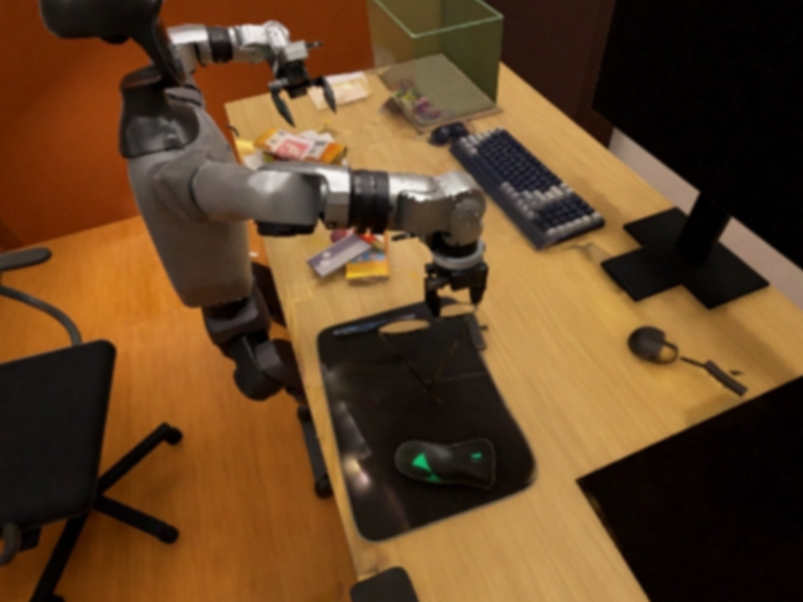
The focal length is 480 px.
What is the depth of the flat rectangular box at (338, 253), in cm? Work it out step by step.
True span ≈ 11.0 cm
Endpoints: (313, 269), (362, 240)
Span in pixels = √((362 − 313)² + (269 − 240)²) = 57 px
Distance = focal length × true span / span in pixels = 480 × 11.0 / 57 = 92.6 cm
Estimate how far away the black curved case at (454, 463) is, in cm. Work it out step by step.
True span ≈ 13.0 cm
Endpoints: (396, 463), (494, 463)
Span in pixels = 494 − 396 = 98 px
Distance = focal length × true span / span in pixels = 480 × 13.0 / 98 = 63.7 cm
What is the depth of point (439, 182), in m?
0.51
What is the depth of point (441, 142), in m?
1.15
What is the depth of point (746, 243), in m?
1.59
